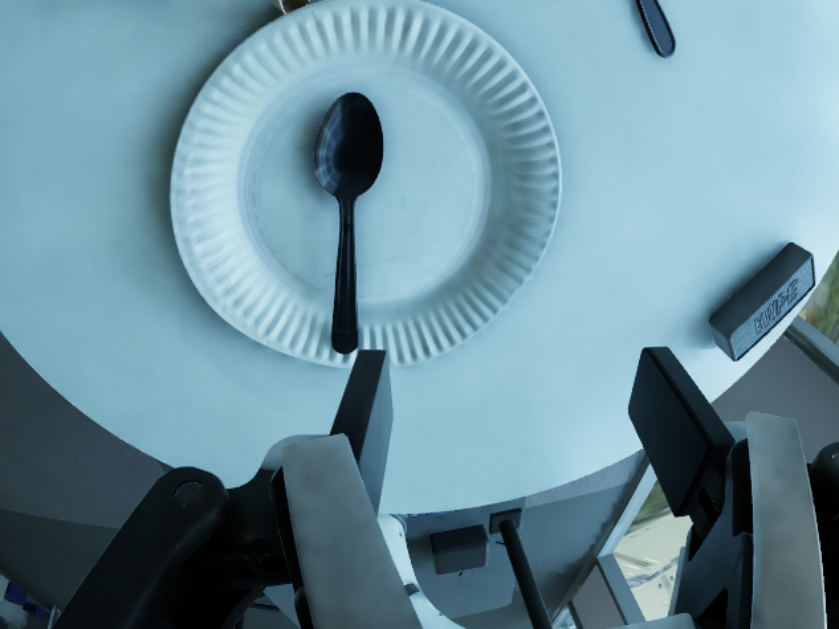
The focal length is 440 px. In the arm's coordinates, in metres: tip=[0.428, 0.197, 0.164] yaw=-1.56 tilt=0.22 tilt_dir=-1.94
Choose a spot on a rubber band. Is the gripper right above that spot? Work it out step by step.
Rubber band: at (296, 0)
Where the gripper would land: (424, 195)
Offset right in the image ~ -0.066 m
Offset up in the image ~ 0.116 m
Image right, in the arm's axes = (cos(yaw), sin(yaw)) = (cos(-1.56), sin(-1.56)) = (0.011, -1.000)
Image up, in the arm's axes = (-sin(yaw), cos(yaw)) = (1.000, 0.011)
Move = offset right * image right + offset up * image up = -0.066 * (0.011, -1.000) + 0.116 * (1.000, 0.011) = (0.115, 0.067) m
Target = tip + move = (0.428, 0.197) + (0.115, 0.067) = (0.543, 0.264) m
Length of the move = sqrt(0.115**2 + 0.067**2) = 0.133 m
Lined up (within 0.02 m)? 0.133 >= 0.02, so no
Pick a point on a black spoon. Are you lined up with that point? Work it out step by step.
Black spoon: at (354, 114)
Where the gripper would land: (424, 195)
Offset right in the image ~ -0.036 m
Offset up in the image ~ 0.050 m
Image right, in the arm's axes = (cos(yaw), sin(yaw)) = (cos(-1.56), sin(-1.56)) = (0.011, -1.000)
Image up, in the arm's axes = (-sin(yaw), cos(yaw)) = (1.000, 0.011)
Move = offset right * image right + offset up * image up = -0.036 * (0.011, -1.000) + 0.050 * (1.000, 0.011) = (0.050, 0.037) m
Target = tip + move = (0.428, 0.197) + (0.050, 0.037) = (0.478, 0.234) m
Length of the move = sqrt(0.050**2 + 0.037**2) = 0.062 m
Lined up (within 0.02 m)? 0.062 >= 0.02, so no
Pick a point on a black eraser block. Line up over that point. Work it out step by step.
Black eraser block: at (754, 298)
Where the gripper would land: (424, 195)
Offset right in the image ~ 0.288 m
Offset up in the image ~ -0.093 m
Image right, in the arm's axes = (cos(yaw), sin(yaw)) = (cos(-1.56), sin(-1.56)) = (0.011, -1.000)
Image up, in the arm's axes = (-sin(yaw), cos(yaw)) = (1.000, 0.011)
Move = offset right * image right + offset up * image up = 0.288 * (0.011, -1.000) + (-0.093) * (1.000, 0.011) = (-0.090, -0.289) m
Target = tip + move = (0.428, 0.197) + (-0.090, -0.289) = (0.338, -0.092) m
Length of the move = sqrt((-0.090)**2 + (-0.289)**2) = 0.303 m
Lined up before the move (within 0.02 m)? 0.303 >= 0.02, so no
